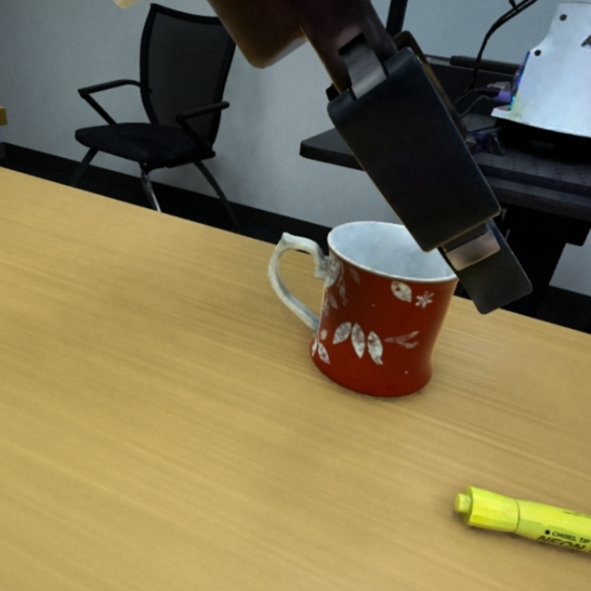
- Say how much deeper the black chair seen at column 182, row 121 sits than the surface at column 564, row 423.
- 1472 mm
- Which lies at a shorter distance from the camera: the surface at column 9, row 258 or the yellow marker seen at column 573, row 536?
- the yellow marker seen at column 573, row 536
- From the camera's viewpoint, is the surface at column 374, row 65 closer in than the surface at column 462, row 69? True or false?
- true
